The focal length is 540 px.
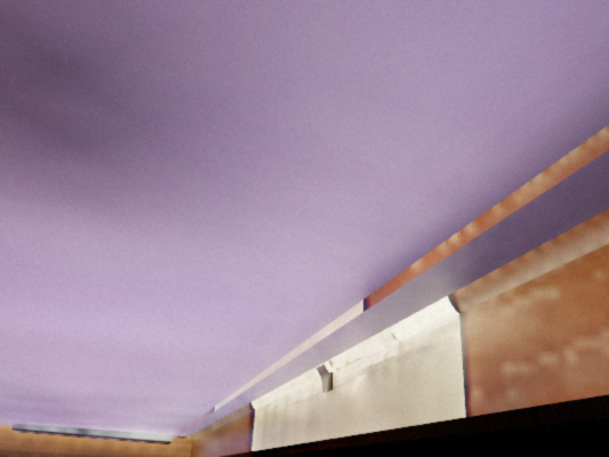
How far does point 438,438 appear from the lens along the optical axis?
0.757ft

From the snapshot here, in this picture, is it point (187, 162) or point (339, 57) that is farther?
point (187, 162)

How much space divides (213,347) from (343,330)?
9.7cm

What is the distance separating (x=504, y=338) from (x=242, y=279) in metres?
0.105

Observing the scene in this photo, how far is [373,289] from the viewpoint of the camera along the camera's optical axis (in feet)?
0.716

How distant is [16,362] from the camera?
1.388 ft

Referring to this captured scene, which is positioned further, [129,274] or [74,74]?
[129,274]

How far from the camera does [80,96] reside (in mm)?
116

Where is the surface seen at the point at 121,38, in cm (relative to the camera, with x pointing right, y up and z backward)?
(-3.4, 3.5, -10.0)

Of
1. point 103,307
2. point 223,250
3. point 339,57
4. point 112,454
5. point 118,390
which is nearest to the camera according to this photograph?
point 339,57

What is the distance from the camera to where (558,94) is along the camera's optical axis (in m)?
0.105

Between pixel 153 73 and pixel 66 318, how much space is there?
21.9 centimetres

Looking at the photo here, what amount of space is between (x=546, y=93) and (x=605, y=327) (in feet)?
0.300

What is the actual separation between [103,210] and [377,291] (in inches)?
4.28

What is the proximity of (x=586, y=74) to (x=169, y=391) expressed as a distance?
1.631 ft

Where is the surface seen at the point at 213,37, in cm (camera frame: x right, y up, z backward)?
(-1.7, 3.5, -9.8)

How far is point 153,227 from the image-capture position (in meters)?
0.176

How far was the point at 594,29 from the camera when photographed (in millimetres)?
90

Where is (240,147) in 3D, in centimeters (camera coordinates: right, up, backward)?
(-1.5, 1.9, -13.0)

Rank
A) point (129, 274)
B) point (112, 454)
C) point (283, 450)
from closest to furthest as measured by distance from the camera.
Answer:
1. point (129, 274)
2. point (283, 450)
3. point (112, 454)

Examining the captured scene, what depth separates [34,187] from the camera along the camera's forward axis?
0.156 metres

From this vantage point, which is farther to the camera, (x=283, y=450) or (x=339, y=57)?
(x=283, y=450)

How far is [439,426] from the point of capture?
22.6 centimetres
